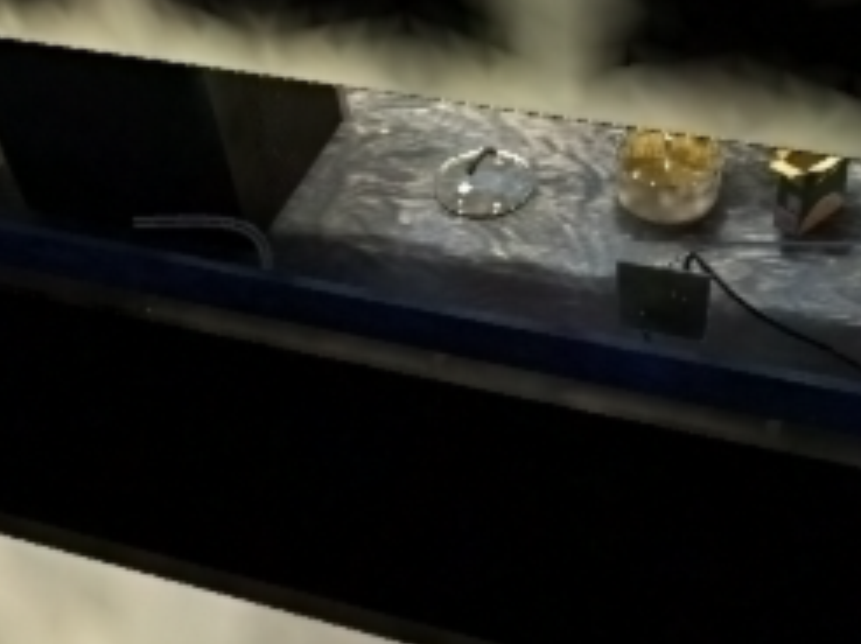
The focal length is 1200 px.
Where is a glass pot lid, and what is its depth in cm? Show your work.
Position in the image: (481, 194)
Edge pixels: (434, 183), (535, 183)
Size in the image = 535 - 434 = 101 px
Actual size ≈ 16.5 cm
Depth = focal length · actual size / size in the image = 1200 · 16.5 / 101 = 196.0 cm
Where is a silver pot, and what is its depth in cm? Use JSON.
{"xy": [680, 201], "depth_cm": 181.5}
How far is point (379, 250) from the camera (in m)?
1.876
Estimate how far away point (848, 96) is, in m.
1.194
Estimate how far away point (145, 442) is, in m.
2.129
